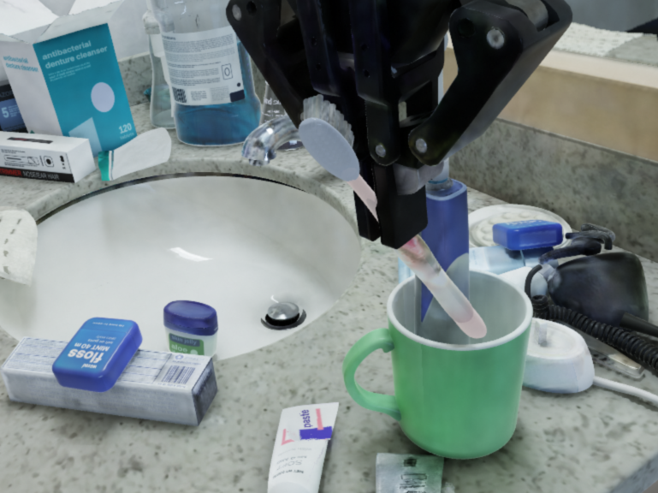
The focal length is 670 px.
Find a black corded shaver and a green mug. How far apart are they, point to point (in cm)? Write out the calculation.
Black corded shaver: at (619, 279), depth ≈ 45.9 cm
Green mug: at (448, 422), depth ≈ 36.1 cm
Gap across the image ≈ 15.7 cm
Depth gap = 45.9 - 36.1 = 9.8 cm
Total distance = √(gap across the image² + depth gap²) = √(15.7² + 9.8²) = 18.5 cm
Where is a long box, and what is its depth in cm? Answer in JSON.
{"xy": [147, 385], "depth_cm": 42.2}
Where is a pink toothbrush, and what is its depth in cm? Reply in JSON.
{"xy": [321, 125], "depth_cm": 22.0}
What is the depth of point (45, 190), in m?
0.795
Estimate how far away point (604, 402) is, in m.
0.406
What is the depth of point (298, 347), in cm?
48.5
